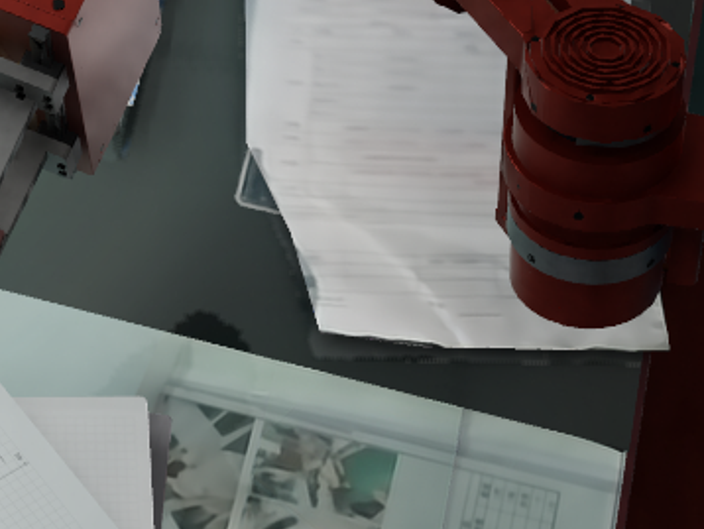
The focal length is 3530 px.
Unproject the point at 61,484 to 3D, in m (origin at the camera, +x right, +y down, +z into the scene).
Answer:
(-0.113, 0.086, 1.373)

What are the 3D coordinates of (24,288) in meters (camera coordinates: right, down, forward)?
(-0.155, 0.011, 1.669)

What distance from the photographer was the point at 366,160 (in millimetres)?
1722

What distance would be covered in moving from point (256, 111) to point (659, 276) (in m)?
0.367

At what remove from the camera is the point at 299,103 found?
173.6 cm

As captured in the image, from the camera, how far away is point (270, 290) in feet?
5.531

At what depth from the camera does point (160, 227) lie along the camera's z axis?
5.572ft

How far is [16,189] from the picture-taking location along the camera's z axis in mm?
1446

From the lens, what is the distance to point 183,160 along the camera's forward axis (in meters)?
1.723

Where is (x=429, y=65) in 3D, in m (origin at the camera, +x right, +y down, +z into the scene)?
(0.039, -0.099, 1.755)

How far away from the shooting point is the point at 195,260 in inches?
66.54

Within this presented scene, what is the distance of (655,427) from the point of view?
226.5 cm

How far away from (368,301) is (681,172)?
0.333 meters

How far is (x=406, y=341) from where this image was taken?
5.479 feet
